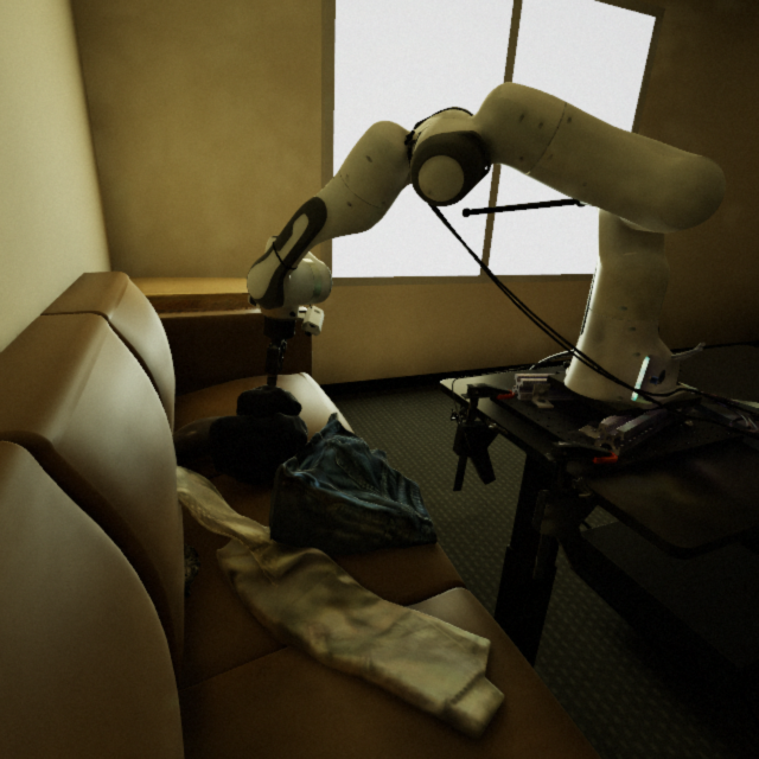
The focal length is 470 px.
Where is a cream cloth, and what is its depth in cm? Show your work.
Position in the image: (270, 573)
Edges: (222, 547), (499, 706)
Size in the image = √((499 − 222)² + (706 − 547)²) = 319 px
Physical size ≈ 52.5 cm
Depth = focal length × physical size ÷ size in the image = 470 × 52.5 ÷ 319 = 77.4 cm
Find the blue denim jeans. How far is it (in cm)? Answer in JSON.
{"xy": [329, 508], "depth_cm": 85.3}
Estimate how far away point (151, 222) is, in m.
2.08
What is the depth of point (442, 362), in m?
2.94
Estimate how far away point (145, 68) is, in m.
1.89
